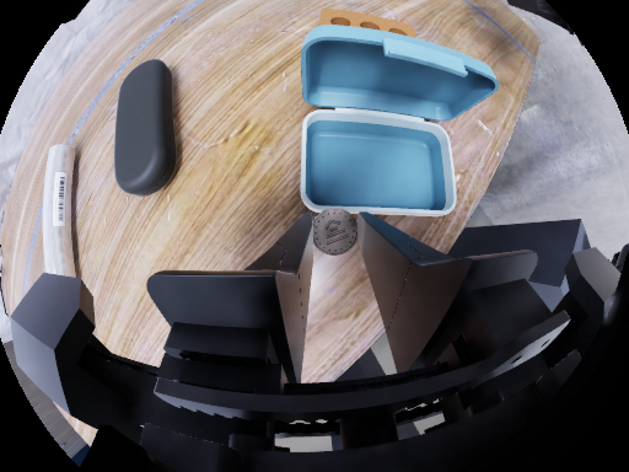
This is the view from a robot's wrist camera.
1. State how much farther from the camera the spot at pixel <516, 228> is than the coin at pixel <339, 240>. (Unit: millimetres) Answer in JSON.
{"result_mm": 248}
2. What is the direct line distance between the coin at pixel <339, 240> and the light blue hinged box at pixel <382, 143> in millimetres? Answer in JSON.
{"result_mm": 114}
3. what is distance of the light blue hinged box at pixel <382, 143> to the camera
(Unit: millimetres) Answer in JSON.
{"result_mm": 179}
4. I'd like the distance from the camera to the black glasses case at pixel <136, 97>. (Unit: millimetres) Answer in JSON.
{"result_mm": 144}
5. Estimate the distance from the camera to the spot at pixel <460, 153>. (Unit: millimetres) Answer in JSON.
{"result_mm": 184}
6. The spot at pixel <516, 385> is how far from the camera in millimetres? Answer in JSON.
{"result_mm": 32}
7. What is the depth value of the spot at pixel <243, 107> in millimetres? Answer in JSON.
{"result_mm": 180}
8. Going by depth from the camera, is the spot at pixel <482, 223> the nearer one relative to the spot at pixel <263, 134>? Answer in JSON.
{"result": false}
